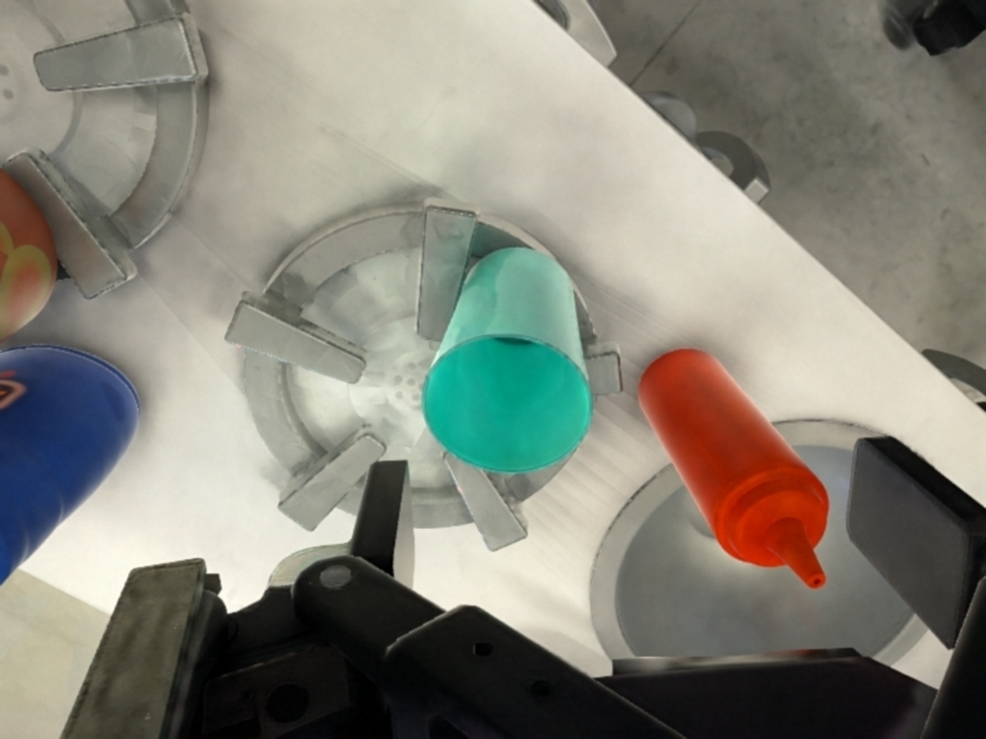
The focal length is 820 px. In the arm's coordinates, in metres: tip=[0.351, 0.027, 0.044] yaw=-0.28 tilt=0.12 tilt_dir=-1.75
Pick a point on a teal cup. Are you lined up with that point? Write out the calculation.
Teal cup: at (489, 388)
Where the gripper would land: (564, 313)
Offset right in the picture: about -0.022 m
Offset up in the picture: about -0.030 m
Picture right, in the arm's axes = (cos(yaw), sin(yaw)) = (cos(-0.28), sin(-0.28)) = (0.961, -0.276)
Picture up, in the arm's axes = (-sin(yaw), cos(yaw)) = (0.276, 0.961)
Move = offset right * picture right + offset up * picture up = -0.022 * (0.961, -0.276) + (-0.030) * (0.276, 0.961) = (-0.029, -0.023) m
New position = tip + move = (0.351, 0.027) + (-0.029, -0.023) = (0.322, 0.004) m
Distance to move = sqrt((-0.029)^2 + (-0.023)^2) = 0.037 m
Lined up (within 0.02 m)? 0.037 >= 0.02, so no
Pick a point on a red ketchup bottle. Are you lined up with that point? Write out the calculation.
Red ketchup bottle: at (675, 388)
Where the gripper would land: (564, 313)
Offset right in the picture: about 0.044 m
Offset up in the picture: about -0.041 m
Picture right, in the arm's axes = (cos(yaw), sin(yaw)) = (cos(-0.28), sin(-0.28)) = (0.961, -0.276)
Picture up, in the arm's axes = (-sin(yaw), cos(yaw)) = (0.276, 0.961)
Move = offset right * picture right + offset up * picture up = 0.044 * (0.961, -0.276) + (-0.041) * (0.276, 0.961) = (0.031, -0.052) m
New position = tip + move = (0.351, 0.027) + (0.031, -0.052) = (0.382, -0.025) m
Distance to move = sqrt(0.031^2 + (-0.052)^2) = 0.061 m
Lined up (within 0.02 m)? 0.061 >= 0.02, so no
